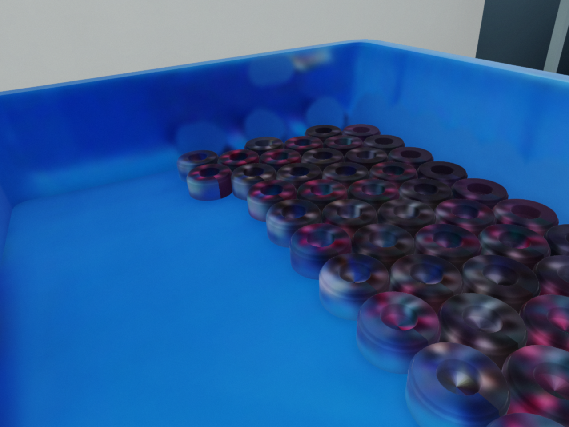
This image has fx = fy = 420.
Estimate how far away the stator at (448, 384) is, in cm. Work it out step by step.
Real size ~ 3.5 cm
Edges: (406, 384), (508, 384)
Size in pixels = 508 - 406 = 102 px
Depth = focal length * real size / size in pixels = 420 * 3.5 / 102 = 14.4 cm
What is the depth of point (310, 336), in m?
0.195
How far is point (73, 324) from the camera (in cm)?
21.0
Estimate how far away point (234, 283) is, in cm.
23.1
